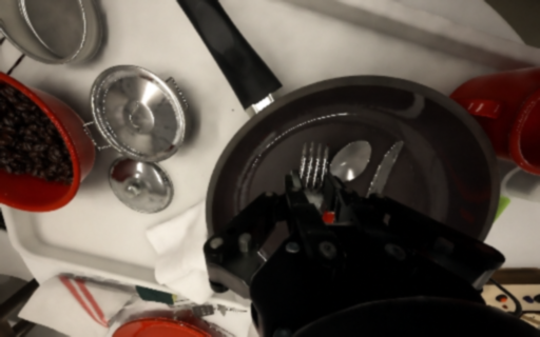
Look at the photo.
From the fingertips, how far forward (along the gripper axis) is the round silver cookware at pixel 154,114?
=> The round silver cookware at pixel 154,114: 4.0 cm.
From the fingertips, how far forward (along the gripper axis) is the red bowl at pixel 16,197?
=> The red bowl at pixel 16,197: 3.5 cm.
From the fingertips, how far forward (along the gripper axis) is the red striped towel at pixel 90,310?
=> The red striped towel at pixel 90,310: 3.5 cm.
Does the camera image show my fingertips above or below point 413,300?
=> The fingertips appear above point 413,300 in the camera image.
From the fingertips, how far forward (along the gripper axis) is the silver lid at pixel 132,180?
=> The silver lid at pixel 132,180: 6.5 cm.
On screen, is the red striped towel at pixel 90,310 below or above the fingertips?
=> In the picture, the red striped towel at pixel 90,310 is below the fingertips.
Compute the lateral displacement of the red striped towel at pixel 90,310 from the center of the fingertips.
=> Probably 35.3 cm left.
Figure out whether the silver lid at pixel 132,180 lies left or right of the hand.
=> Hmm, left.
